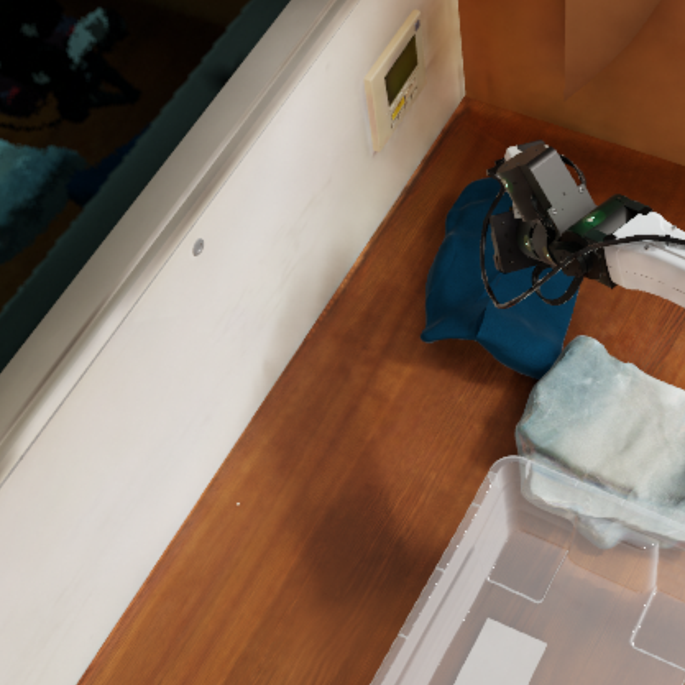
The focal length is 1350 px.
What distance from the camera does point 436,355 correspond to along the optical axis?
1.661 metres

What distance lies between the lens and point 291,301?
5.338 ft

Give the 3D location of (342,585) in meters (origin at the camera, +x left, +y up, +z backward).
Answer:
(0.000, -0.272, -1.501)

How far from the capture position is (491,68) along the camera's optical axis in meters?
1.828

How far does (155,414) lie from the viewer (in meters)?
1.421

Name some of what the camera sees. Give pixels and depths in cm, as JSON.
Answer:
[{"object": "clear plastic container", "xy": [554, 661], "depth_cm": 140.9}]

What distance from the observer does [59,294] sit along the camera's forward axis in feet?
4.205

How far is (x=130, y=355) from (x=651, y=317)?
0.672m

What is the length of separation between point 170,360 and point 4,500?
258mm

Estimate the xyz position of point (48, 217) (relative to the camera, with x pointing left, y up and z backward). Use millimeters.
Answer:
(266, 113, -1224)

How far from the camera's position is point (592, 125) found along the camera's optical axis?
1.815 m

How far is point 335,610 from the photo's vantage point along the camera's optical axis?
148.5 centimetres

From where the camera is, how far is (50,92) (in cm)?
116.4

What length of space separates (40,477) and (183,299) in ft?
0.798
